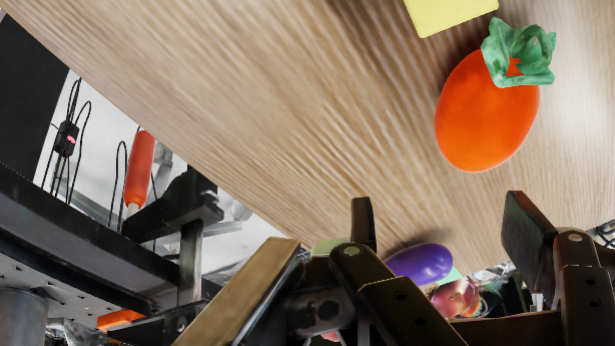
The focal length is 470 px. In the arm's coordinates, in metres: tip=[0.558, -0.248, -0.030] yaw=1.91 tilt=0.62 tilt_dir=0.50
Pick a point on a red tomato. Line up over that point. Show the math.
Red tomato: at (479, 141)
Spot straight below the gripper: (400, 85)
Error right in the image ≈ 0.023 m
Error up in the image ≈ 0.007 m, after correcting for the viewing angle (in raw pixels, the point is below the landing spot)
Image right, in the arm's axes = (cos(yaw), sin(yaw)) = (cos(1.91), sin(1.91)) = (-0.333, 0.943)
Image up, in the arm's axes = (-sin(yaw), cos(yaw)) = (-0.943, -0.333)
Move = error right * image right + error up * image up = 0.023 * (-0.333, 0.943) + 0.007 * (-0.943, -0.333) = (-0.014, 0.019) m
New position = tip + move = (0.558, -0.248) + (-0.014, 0.019) = (0.544, -0.229) m
Length of the move = sqrt((-0.014)^2 + 0.019^2) = 0.024 m
Lined up to begin with (within 0.02 m)? 0.024 >= 0.02, so no
